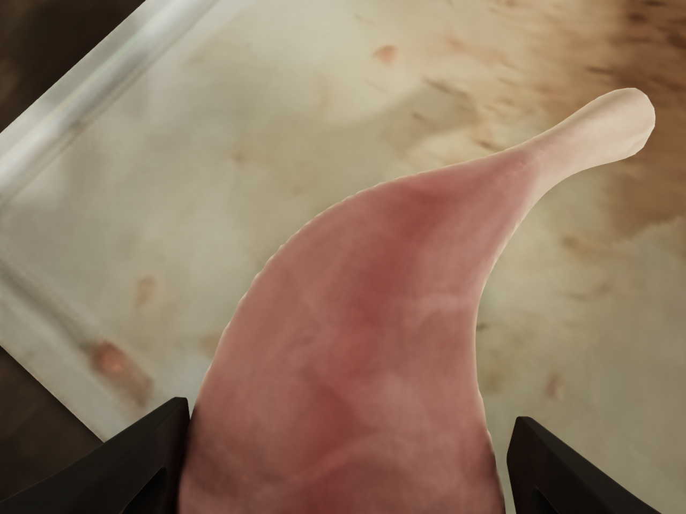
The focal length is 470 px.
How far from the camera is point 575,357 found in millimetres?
172

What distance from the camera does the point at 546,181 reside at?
12.2 centimetres

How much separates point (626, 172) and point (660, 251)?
0.035 m

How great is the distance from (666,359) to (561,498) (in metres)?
0.119

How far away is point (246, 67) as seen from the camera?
0.203 metres

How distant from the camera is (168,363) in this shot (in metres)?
0.171

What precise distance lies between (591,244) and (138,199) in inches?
7.09

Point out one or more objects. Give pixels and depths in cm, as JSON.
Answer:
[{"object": "pink chicken leg", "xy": [321, 346], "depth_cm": 9.8}]

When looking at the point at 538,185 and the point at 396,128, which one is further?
the point at 396,128

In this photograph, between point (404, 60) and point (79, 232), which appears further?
point (404, 60)

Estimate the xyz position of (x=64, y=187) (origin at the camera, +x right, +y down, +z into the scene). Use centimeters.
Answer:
(-11.2, -2.8, 18.8)

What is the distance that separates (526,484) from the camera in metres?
0.099

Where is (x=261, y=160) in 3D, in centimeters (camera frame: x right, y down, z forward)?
(-3.3, -3.9, 19.2)

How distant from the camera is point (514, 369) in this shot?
0.171 m

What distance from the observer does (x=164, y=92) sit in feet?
0.656

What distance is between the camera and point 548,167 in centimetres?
11.9

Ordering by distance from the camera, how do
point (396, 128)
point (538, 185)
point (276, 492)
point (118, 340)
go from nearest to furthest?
1. point (276, 492)
2. point (538, 185)
3. point (118, 340)
4. point (396, 128)

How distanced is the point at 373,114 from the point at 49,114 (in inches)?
5.37
